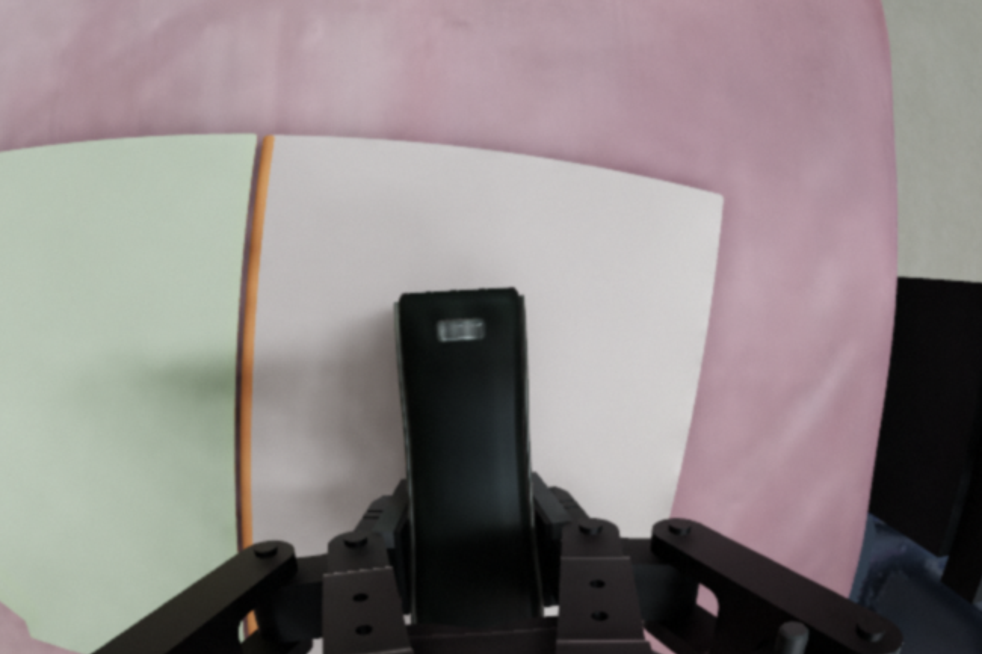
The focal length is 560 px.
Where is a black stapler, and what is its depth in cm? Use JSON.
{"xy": [491, 564], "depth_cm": 12.1}
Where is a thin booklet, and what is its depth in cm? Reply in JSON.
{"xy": [100, 464], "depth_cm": 17.5}
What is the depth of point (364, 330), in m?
0.170
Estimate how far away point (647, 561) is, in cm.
10.8
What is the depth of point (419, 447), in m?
0.121
